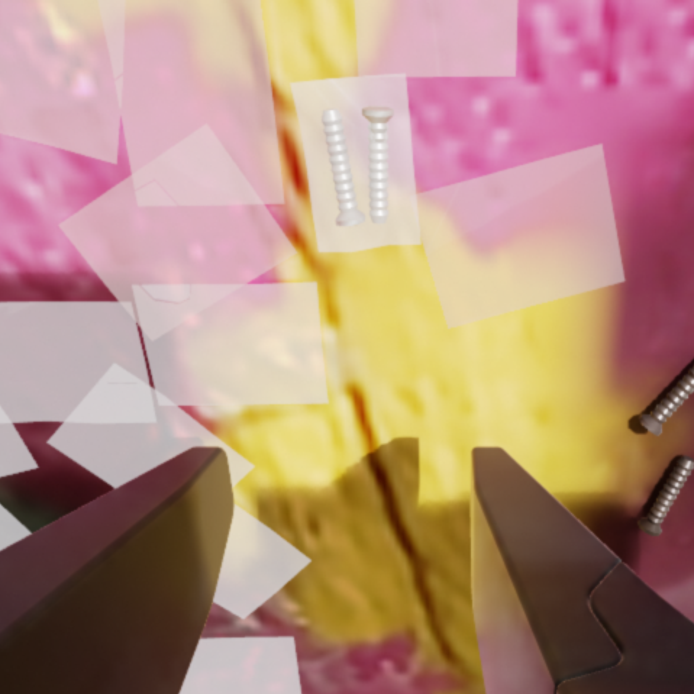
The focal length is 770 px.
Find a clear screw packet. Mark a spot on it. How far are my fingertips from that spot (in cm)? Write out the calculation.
Where the fingertips would meet: at (351, 482), depth ≈ 10.6 cm
Clear screw packet: at (344, 136), depth ≈ 10.3 cm
Ahead = object depth − fingertip depth = 10.3 − 10.6 = -0.3 cm
Right of the fingertips ≈ -0.1 cm
Down from the fingertips ≈ -4.6 cm
Total distance = √(ahead² + right² + down²) = √((-0.3)² + (-0.1)² + (-4.6)²) = 4.6 cm
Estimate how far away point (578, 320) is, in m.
0.121
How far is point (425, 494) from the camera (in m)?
0.137
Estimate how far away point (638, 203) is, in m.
0.112
